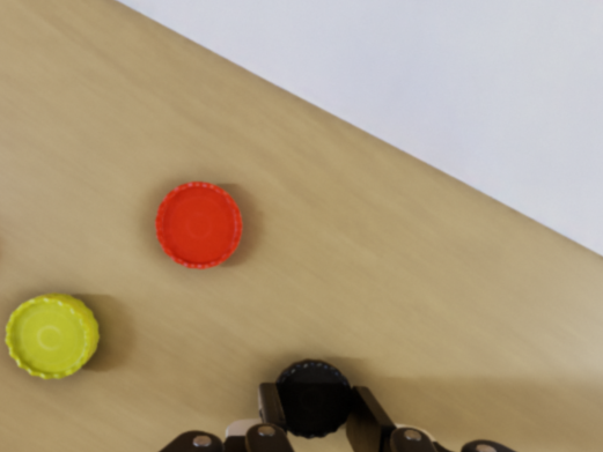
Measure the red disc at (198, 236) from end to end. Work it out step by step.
Real size ~ 3.2 cm
Edges: (198, 181), (198, 269)
Size in the image = 269 - 181 = 88 px
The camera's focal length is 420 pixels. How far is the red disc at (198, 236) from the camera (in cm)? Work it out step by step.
Depth = focal length * real size / size in the image = 420 * 3.2 / 88 = 15.3 cm
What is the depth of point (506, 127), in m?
0.151
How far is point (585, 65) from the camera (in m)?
0.147
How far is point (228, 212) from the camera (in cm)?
15.4
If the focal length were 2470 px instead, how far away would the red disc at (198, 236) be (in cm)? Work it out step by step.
Depth = focal length * real size / size in the image = 2470 * 3.2 / 88 = 89.8 cm
